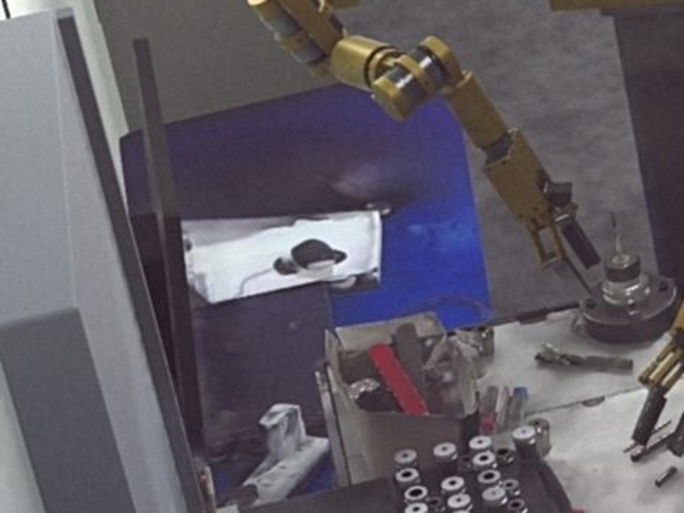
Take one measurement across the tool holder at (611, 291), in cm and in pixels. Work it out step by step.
Actual span ~ 6.6 cm
Edges: (603, 296), (649, 287)
Span in pixels = sqrt((649 - 603)**2 + (296 - 287)**2) = 47 px
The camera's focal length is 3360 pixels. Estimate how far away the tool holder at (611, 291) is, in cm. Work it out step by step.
Distance = focal length * actual span / span in pixels = 3360 * 6.6 / 47 = 471.8 cm
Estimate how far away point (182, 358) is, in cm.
502.4
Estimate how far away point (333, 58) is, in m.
4.49
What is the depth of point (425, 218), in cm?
559.1
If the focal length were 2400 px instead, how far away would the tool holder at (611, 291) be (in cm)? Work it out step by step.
Distance = focal length * actual span / span in pixels = 2400 * 6.6 / 47 = 337.0 cm
